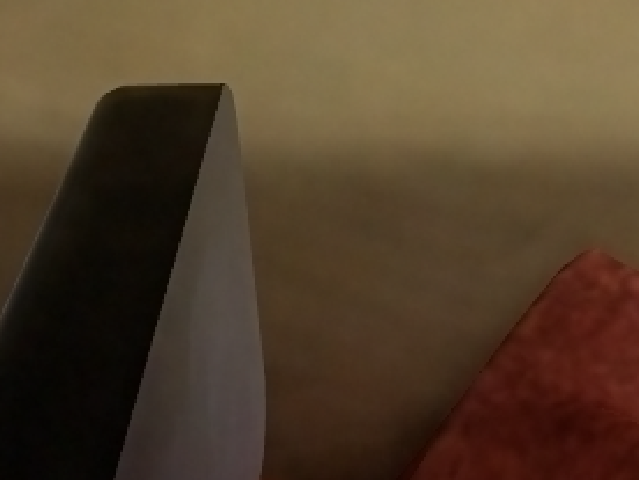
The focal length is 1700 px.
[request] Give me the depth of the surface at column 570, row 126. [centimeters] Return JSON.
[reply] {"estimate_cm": 24.2}
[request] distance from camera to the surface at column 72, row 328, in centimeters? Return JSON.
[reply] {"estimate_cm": 6.4}
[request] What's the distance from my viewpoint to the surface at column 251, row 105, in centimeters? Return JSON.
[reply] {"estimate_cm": 24.8}
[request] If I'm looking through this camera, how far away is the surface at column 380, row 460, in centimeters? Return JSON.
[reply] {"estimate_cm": 26.8}
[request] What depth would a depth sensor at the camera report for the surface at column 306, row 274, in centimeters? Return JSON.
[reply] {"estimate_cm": 25.7}
